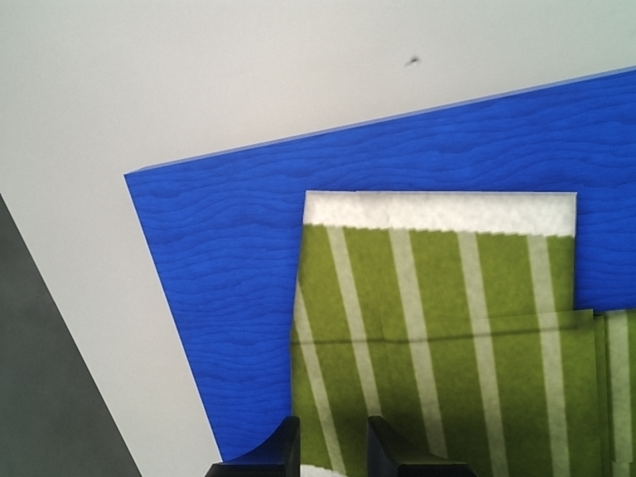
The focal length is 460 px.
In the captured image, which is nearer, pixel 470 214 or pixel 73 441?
pixel 470 214

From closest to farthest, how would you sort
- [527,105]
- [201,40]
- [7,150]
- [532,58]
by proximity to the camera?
[527,105] < [532,58] < [201,40] < [7,150]

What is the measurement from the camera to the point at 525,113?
0.172 m

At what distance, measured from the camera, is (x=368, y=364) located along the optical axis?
21.2 cm

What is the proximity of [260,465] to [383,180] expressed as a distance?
115 millimetres

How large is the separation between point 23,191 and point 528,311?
0.326 m

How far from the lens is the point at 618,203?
0.577ft

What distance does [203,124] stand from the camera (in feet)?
0.916

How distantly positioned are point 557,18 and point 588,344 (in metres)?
0.156

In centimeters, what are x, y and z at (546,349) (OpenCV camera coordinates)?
(9.3, 4.5, 18.7)

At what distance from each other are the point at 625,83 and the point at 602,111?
1.1cm

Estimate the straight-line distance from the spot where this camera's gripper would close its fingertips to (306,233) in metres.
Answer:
0.090

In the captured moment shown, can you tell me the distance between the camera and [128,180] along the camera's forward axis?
0.700 feet

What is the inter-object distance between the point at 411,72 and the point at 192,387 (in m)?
0.270

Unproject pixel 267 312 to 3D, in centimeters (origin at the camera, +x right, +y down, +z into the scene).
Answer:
(-2.4, 3.6, 22.3)

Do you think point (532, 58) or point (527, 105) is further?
point (532, 58)

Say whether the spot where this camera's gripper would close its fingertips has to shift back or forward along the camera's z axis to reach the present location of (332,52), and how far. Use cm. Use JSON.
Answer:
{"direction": "forward", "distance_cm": 5.3}

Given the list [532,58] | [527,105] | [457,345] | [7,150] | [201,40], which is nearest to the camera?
[527,105]

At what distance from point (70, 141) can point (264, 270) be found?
0.587 feet

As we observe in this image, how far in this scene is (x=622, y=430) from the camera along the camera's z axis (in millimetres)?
202

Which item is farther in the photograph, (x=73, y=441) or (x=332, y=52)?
(x=73, y=441)

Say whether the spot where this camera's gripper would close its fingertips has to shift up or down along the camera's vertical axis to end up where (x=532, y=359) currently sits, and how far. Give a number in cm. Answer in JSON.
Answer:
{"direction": "up", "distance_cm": 3.8}

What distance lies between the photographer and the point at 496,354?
0.192 meters

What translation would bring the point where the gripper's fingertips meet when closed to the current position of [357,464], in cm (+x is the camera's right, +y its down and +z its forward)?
(1.3, 2.7, 3.5)

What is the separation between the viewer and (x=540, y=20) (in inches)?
8.96

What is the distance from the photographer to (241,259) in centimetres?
21.6

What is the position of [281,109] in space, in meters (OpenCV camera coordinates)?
(-0.021, -0.075, 0.267)
